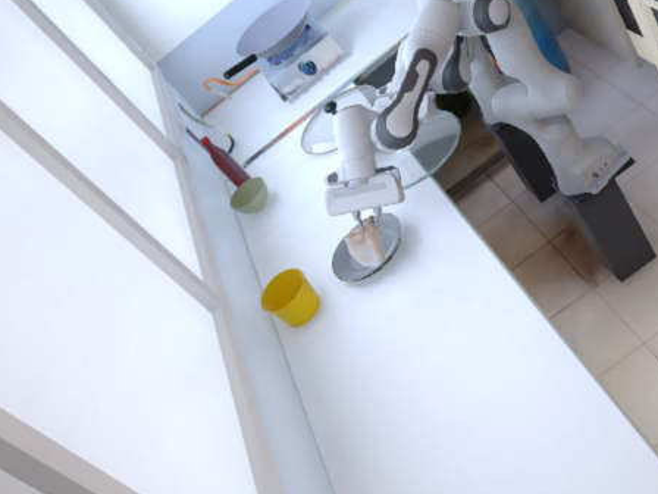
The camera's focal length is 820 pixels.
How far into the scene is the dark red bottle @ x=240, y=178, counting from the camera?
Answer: Around 2.83m.
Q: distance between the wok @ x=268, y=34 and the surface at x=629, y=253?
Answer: Around 1.61m.
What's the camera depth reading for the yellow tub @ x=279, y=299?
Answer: Around 2.24m.
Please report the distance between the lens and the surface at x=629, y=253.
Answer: Around 2.55m.
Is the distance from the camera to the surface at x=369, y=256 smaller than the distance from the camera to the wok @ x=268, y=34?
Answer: Yes.
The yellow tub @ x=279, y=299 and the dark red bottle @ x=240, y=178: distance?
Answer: Around 0.72m.
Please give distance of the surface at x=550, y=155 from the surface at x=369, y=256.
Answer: Around 0.69m.
